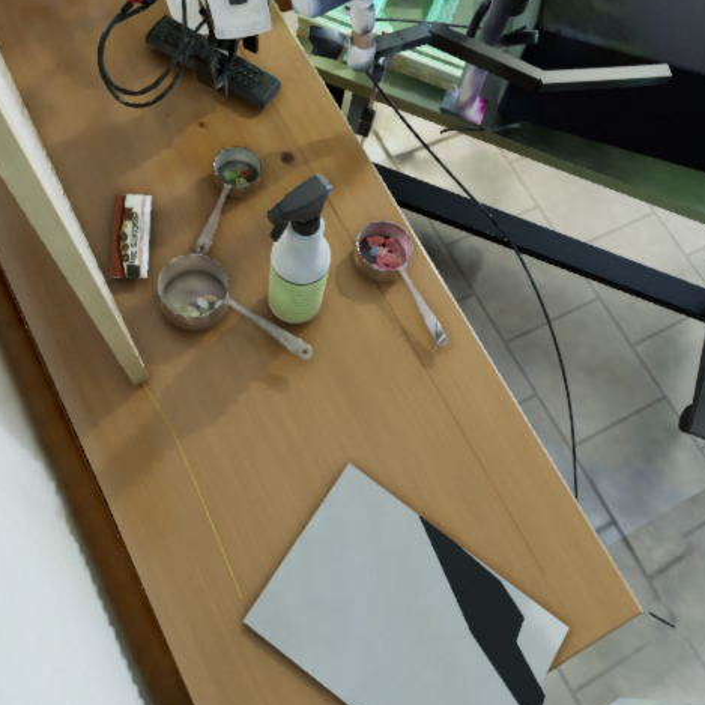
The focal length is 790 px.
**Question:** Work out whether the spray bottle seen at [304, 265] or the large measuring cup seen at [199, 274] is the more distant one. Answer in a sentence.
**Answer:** Of the spray bottle seen at [304, 265] and the large measuring cup seen at [199, 274], the more remote from the camera is the large measuring cup.

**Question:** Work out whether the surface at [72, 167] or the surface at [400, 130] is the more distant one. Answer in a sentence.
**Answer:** Of the surface at [72, 167] and the surface at [400, 130], the more remote from the camera is the surface at [400, 130].

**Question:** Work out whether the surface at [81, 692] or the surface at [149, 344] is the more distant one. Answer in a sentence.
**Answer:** Of the surface at [81, 692] and the surface at [149, 344], the more remote from the camera is the surface at [149, 344].

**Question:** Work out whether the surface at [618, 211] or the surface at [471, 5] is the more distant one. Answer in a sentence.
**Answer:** Of the surface at [618, 211] and the surface at [471, 5], the more remote from the camera is the surface at [618, 211].

